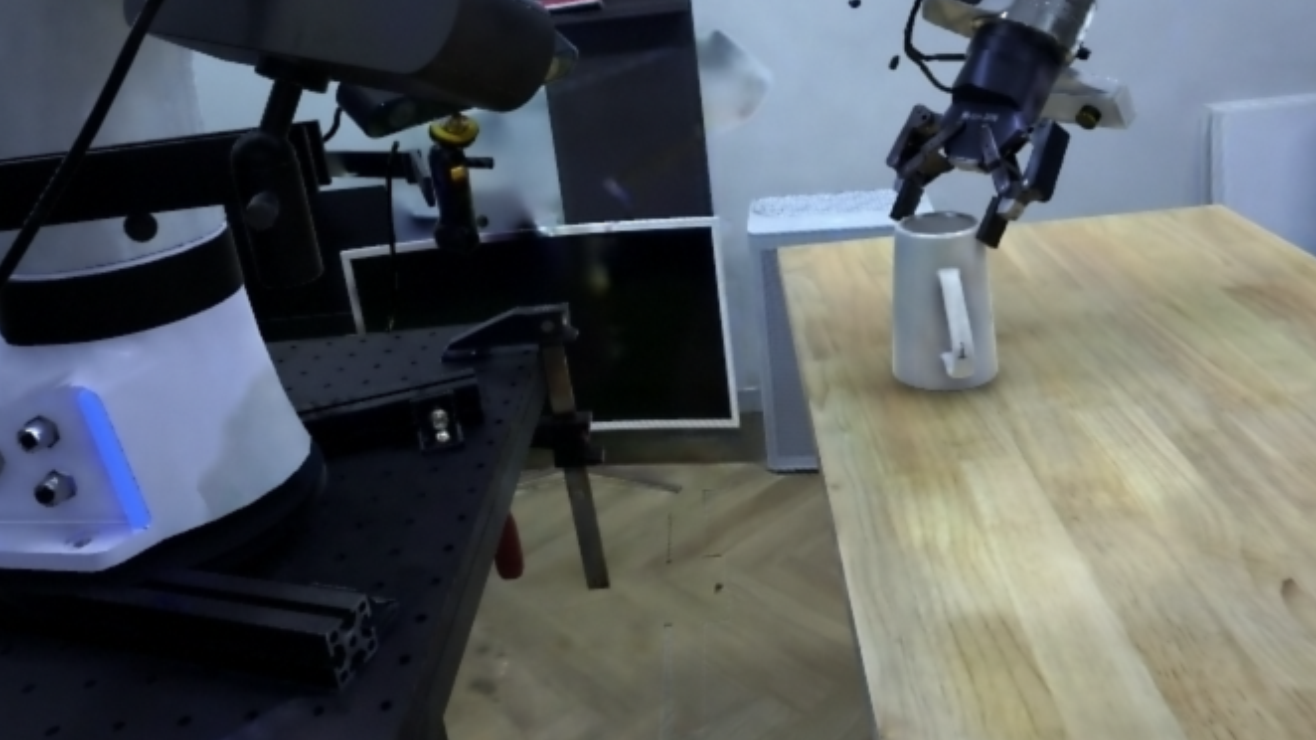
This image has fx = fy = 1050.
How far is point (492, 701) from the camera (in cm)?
155.0
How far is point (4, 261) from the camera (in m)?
0.282
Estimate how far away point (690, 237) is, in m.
1.960
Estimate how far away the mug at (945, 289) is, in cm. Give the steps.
Actual size ≈ 14.7 cm
Edge pixels: (945, 210), (945, 391)
Size in the image = 391 − 210 = 181 px
Distance from the camera = focal length × actual size ÷ size in the image = 1050 × 14.7 ÷ 181 = 85.3 cm
